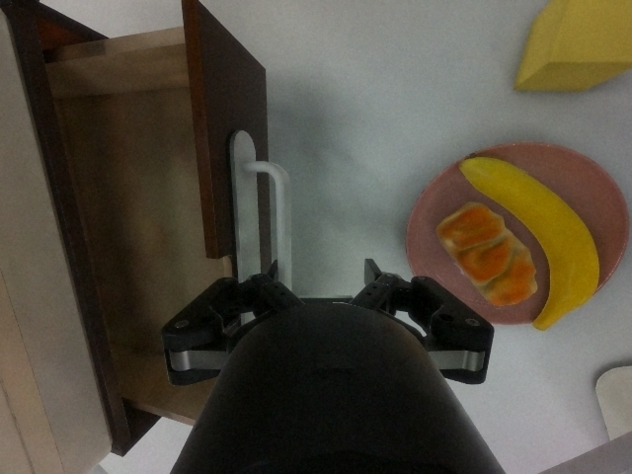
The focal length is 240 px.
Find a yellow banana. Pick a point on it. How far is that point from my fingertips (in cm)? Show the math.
Where the fingertips would meet: at (323, 268), depth: about 20.8 cm
Yellow banana: at (556, 218), depth: about 22.6 cm
Ahead = object depth - fingertip depth = 22.6 - 20.8 = 1.8 cm
Right of the fingertips: about 22.3 cm
Down from the fingertips: about -4.4 cm
Distance = sqrt(ahead^2 + right^2 + down^2) = sqrt(1.8^2 + 22.3^2 + (-4.4)^2) = 22.8 cm
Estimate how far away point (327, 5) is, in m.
0.27
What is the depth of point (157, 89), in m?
0.22
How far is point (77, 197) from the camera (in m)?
0.28
